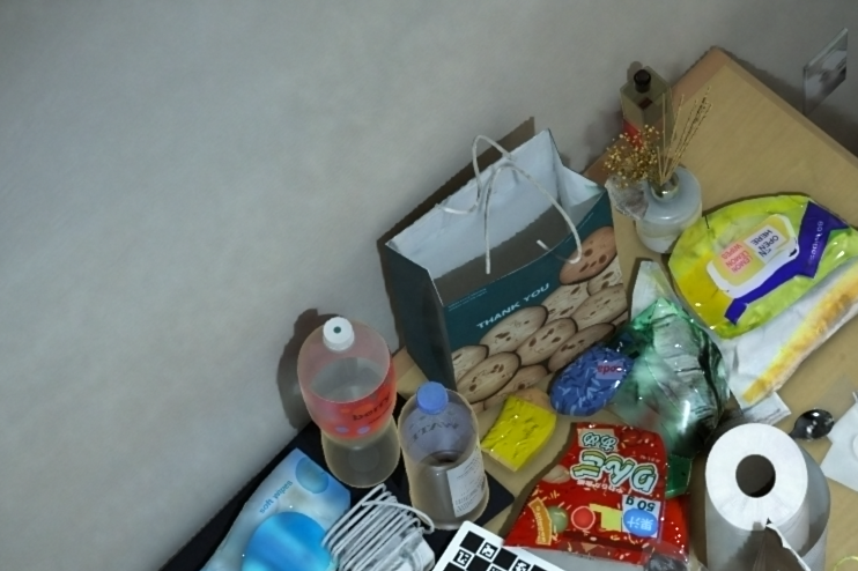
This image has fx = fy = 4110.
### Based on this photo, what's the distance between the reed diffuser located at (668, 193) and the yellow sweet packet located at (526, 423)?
Roughly 0.29 metres in a straight line.

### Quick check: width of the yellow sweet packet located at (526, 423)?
About 0.06 metres across.

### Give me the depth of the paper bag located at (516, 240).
4.38 metres from the camera.

